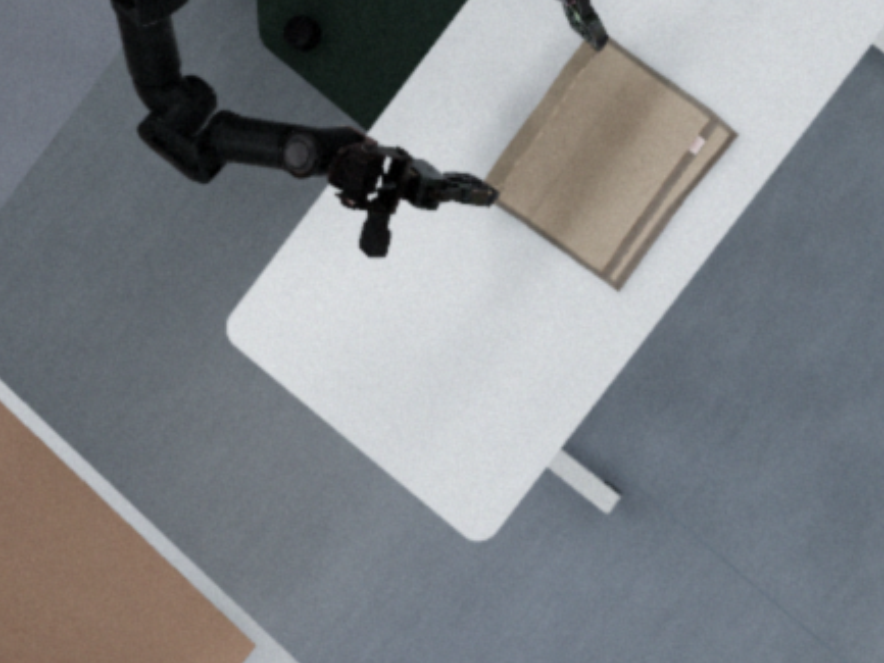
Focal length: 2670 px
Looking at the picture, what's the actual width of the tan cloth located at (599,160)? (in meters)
0.29 m
